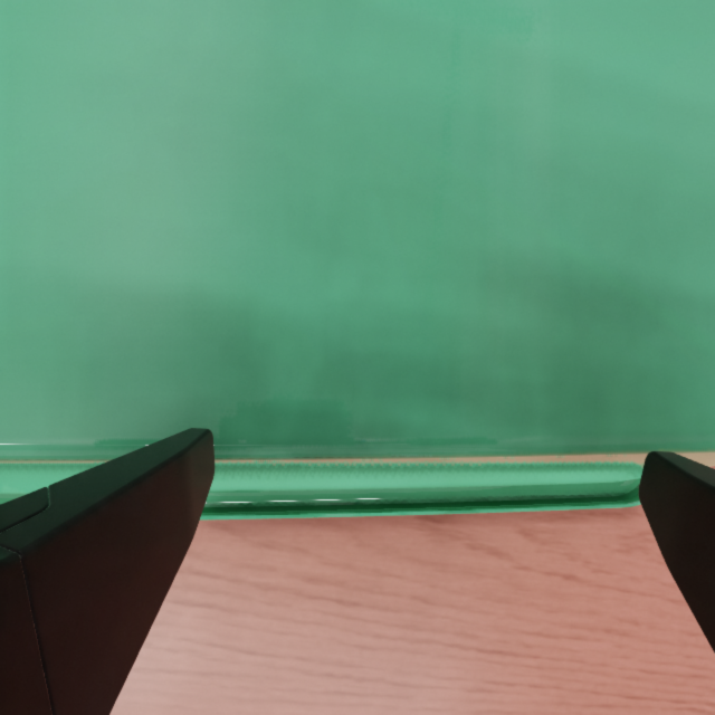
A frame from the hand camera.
Looking at this photo, is the point at <304, 85> farther from the camera than the point at <150, 572>? Yes.
Estimate the camera's range to the point at <65, 104>. Use a full sentence. Measured from the camera, the point at <65, 104> is 149 millimetres away.
How far away from the viewer does the point at <250, 416> sit? Use a full sentence. The photo places the point at <250, 416> at a depth of 142 millimetres.
Depth reading at the point at <188, 291>? Use a full sentence. The range from the camera to the point at <188, 291> is 145 millimetres.
Find which of the point at <512, 487> and the point at <38, 312> lies farther from the camera. Use a full sentence. Out of the point at <512, 487> and the point at <38, 312>, the one further from the camera is the point at <512, 487>.
